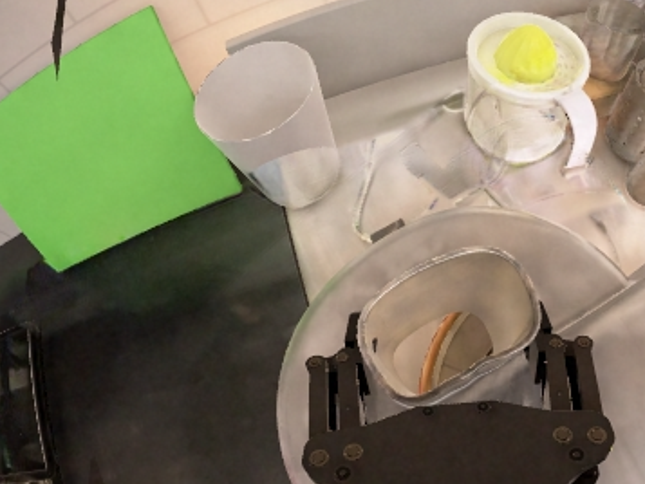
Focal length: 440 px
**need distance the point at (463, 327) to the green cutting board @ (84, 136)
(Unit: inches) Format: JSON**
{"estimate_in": 21.9}

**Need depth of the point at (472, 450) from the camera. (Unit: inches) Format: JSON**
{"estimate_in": 4.1}

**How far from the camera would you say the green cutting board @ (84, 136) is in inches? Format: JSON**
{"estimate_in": 21.9}

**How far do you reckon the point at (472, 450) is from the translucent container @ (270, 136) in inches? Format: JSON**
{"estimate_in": 15.4}

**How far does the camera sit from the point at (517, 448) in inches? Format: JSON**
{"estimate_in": 4.0}

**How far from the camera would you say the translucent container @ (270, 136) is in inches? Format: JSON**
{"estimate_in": 17.6}

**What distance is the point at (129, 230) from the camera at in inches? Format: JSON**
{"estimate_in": 26.4}

